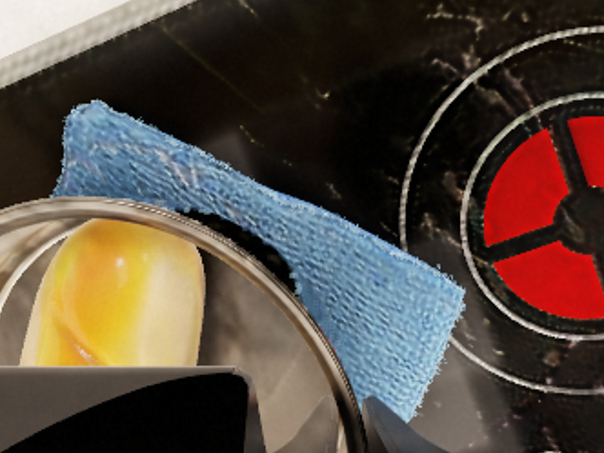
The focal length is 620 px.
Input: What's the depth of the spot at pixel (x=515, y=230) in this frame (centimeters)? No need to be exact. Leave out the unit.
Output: 15
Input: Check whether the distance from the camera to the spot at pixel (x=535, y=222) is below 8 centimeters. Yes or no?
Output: no
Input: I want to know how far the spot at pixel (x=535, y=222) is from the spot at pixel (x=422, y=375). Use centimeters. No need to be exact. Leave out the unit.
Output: 5
